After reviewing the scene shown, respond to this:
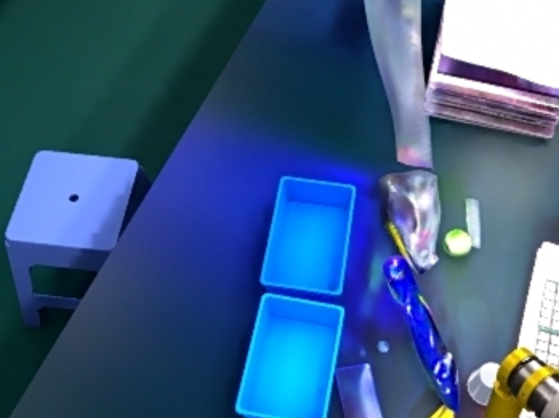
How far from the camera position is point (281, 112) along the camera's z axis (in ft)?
6.302

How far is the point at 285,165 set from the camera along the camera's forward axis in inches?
72.22

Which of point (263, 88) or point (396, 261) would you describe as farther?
point (263, 88)

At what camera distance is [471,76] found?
1.791m

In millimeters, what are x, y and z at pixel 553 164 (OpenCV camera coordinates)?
(637, -104, 1834)

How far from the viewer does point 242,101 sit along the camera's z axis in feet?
6.367

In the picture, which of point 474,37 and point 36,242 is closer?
point 474,37

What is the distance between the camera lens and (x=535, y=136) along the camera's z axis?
1.878 meters

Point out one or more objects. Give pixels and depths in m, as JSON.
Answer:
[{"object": "stool", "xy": [82, 234], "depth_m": 2.110}, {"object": "blue bin", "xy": [301, 258], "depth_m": 1.697}]

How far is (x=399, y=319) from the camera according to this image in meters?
1.622

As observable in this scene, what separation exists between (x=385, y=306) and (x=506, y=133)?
1.829ft

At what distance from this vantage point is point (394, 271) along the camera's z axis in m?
1.622

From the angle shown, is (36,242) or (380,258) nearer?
(380,258)

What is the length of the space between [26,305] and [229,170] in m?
0.897

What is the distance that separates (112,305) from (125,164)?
679 mm

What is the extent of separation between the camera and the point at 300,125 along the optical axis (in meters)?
1.899

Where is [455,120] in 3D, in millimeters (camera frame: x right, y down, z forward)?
(425, -212, 1905)

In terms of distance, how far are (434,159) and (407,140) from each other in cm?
8.0
